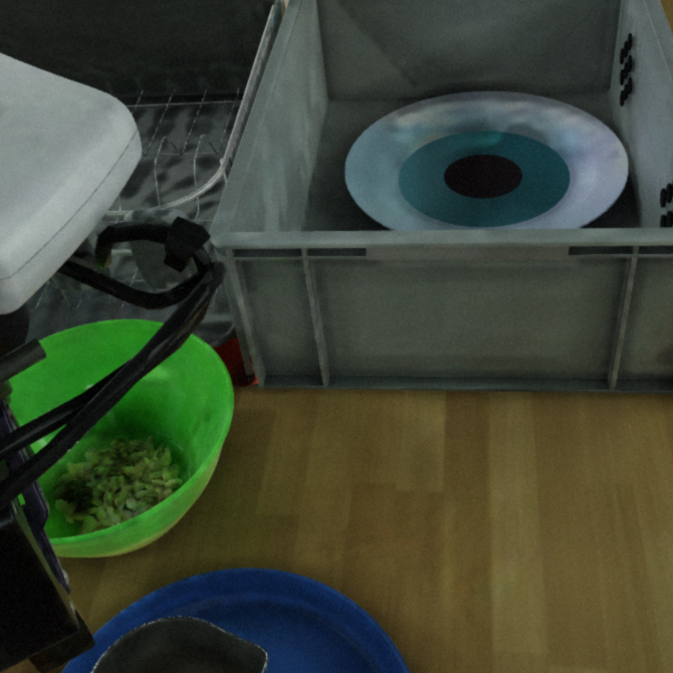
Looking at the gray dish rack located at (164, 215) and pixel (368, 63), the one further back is pixel (368, 63).
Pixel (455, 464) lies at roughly 52.6 centimetres from the camera.
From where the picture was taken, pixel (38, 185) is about 19.5 centimetres away.
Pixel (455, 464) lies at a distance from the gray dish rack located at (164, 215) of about 22.5 centimetres.
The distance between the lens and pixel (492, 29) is 78.2 centimetres.
